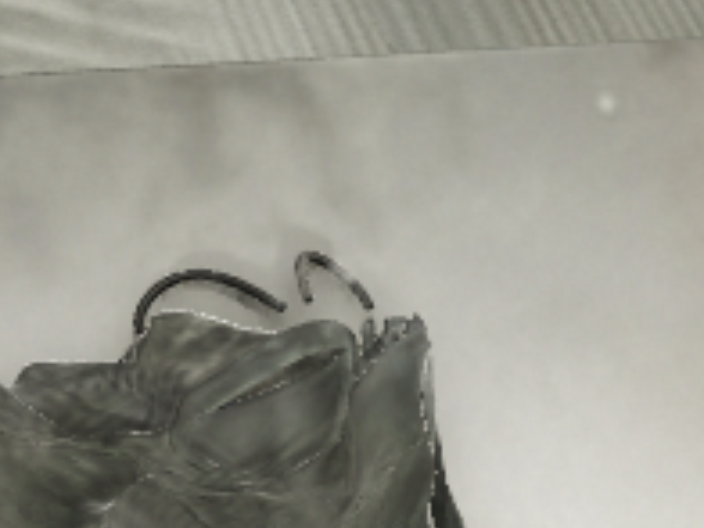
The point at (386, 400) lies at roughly 30 cm from the camera.
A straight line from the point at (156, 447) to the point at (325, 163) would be 10 cm long.
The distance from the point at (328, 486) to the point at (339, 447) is 1 cm.
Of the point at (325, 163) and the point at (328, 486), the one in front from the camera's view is the point at (328, 486).
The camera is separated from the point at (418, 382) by 31 cm.
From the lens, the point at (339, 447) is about 30 cm away.
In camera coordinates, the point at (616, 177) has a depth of 38 cm.
